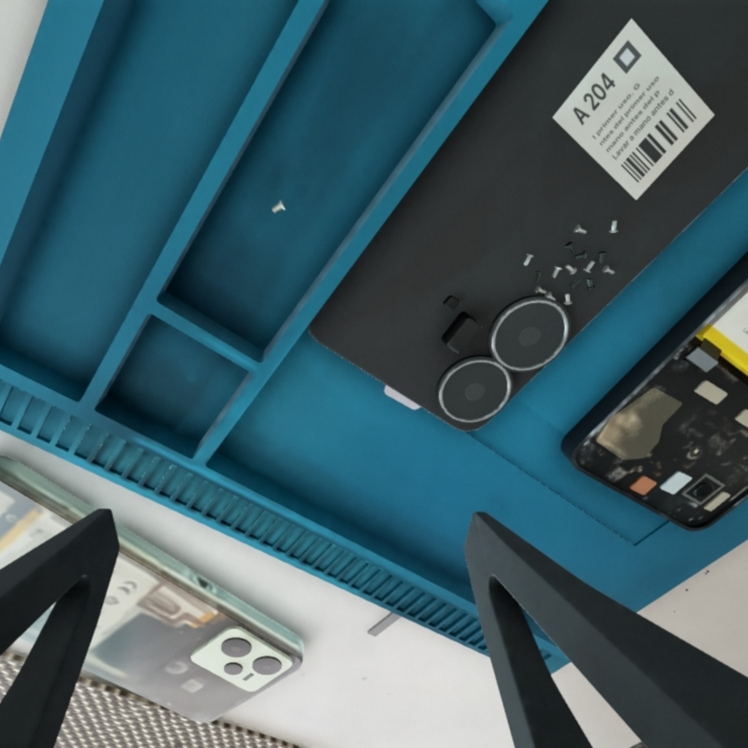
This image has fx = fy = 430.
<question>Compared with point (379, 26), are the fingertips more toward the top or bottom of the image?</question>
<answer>The fingertips are closer to the bottom edge than point (379, 26).</answer>
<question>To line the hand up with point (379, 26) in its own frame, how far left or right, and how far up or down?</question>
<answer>Move the gripper 2.2 centimeters right and 11.2 centimeters up.</answer>
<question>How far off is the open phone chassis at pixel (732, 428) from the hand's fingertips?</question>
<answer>15.6 centimeters, roughly.</answer>
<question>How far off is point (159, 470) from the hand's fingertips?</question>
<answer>7.1 centimeters, roughly.</answer>
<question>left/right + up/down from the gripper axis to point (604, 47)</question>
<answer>It's 7.5 centimeters right and 10.8 centimeters up.</answer>
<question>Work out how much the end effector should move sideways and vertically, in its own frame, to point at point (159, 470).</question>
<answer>To line the gripper up with point (159, 470) in its own frame, it should move 5.1 centimeters left and 1.7 centimeters down.</answer>
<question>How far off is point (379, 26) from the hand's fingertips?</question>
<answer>12.3 centimeters, roughly.</answer>
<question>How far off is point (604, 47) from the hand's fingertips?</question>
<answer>13.8 centimeters, roughly.</answer>
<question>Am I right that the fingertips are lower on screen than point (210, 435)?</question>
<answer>Yes.</answer>
